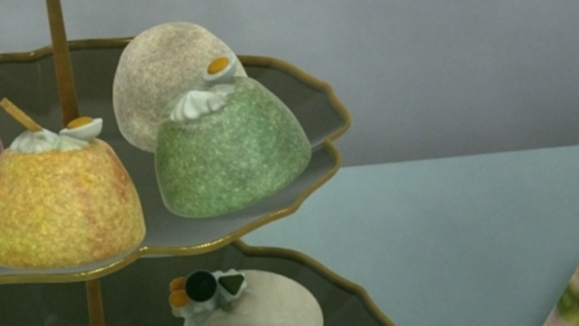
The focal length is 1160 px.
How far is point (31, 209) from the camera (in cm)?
36.0
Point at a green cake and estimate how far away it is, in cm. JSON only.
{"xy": [229, 166], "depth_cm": 38.7}
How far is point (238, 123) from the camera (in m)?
0.391
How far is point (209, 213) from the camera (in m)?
0.393
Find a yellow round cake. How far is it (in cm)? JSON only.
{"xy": [73, 215], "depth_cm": 36.0}
